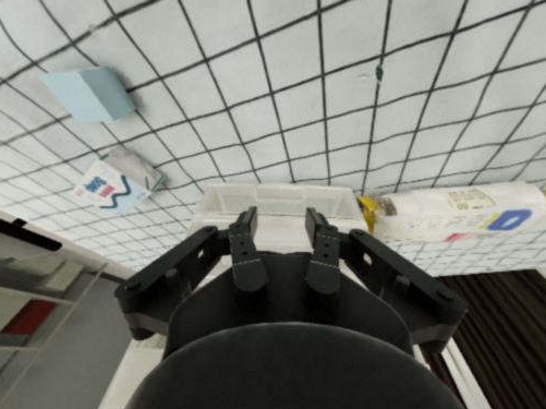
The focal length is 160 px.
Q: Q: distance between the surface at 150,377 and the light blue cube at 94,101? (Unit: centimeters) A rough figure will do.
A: It's about 20 cm.
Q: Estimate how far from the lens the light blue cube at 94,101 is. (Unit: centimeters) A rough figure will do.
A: It's roughly 13 cm from the lens.
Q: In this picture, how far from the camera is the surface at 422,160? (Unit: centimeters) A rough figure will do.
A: Maybe 20 cm.
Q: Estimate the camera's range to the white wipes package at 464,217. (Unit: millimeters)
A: Estimated at 197 mm.
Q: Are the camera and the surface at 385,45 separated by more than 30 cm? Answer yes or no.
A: No.
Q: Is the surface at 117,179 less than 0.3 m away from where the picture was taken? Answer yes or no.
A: Yes.
